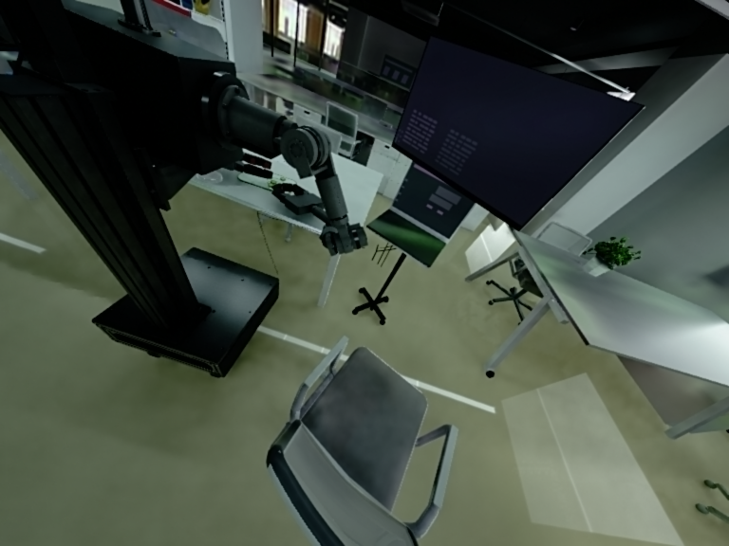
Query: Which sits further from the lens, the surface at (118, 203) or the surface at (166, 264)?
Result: The surface at (166, 264) is further away.
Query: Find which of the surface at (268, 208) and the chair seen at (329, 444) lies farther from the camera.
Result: The surface at (268, 208), by depth.
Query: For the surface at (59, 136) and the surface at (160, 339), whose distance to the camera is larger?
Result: That would be the surface at (160, 339).
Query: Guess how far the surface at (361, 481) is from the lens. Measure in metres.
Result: Estimated at 0.723 meters.
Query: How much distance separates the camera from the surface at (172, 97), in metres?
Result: I'd say 0.464 meters.
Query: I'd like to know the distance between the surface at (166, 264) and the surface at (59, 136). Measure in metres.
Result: 0.386 meters
